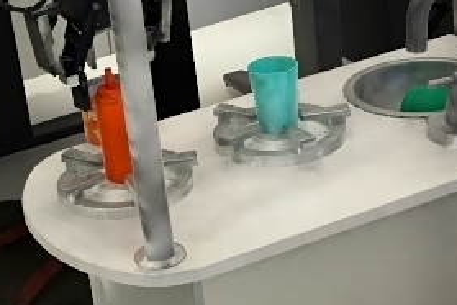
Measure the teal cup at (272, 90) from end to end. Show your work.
True size ≈ 8.1 cm
Endpoints: (272, 55), (272, 136)
Apparent size = 136 - 55 = 81 px
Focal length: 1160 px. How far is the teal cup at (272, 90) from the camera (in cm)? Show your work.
Depth = focal length * true size / apparent size = 1160 * 8.1 / 81 = 116.0 cm
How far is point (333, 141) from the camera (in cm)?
111.3
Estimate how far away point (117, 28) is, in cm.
89.2
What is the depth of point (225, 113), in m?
1.184
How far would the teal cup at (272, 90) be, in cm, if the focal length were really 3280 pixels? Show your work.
Depth = focal length * true size / apparent size = 3280 * 8.1 / 81 = 328.0 cm
